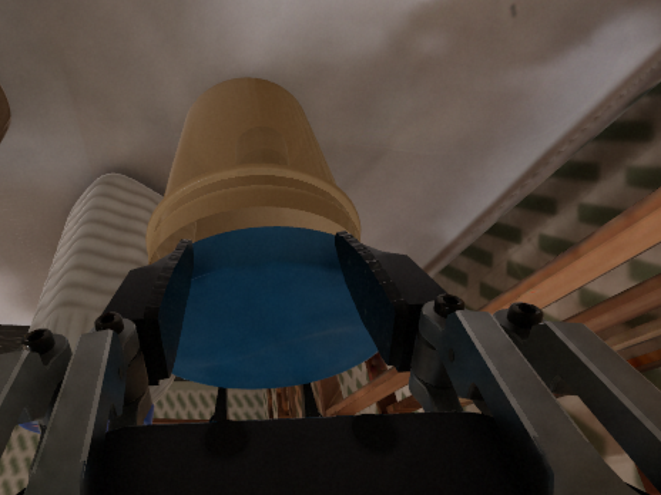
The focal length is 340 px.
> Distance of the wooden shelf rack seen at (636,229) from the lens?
approx. 9.2 inches
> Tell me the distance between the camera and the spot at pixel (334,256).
approx. 5.6 inches
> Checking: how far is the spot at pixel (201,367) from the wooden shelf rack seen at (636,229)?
approx. 9.9 inches
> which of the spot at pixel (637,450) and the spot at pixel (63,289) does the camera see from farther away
the spot at pixel (63,289)
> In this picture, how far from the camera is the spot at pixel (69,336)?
approx. 7.2 inches
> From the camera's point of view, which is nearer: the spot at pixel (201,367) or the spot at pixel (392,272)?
the spot at pixel (392,272)
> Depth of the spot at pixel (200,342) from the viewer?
approx. 6.5 inches
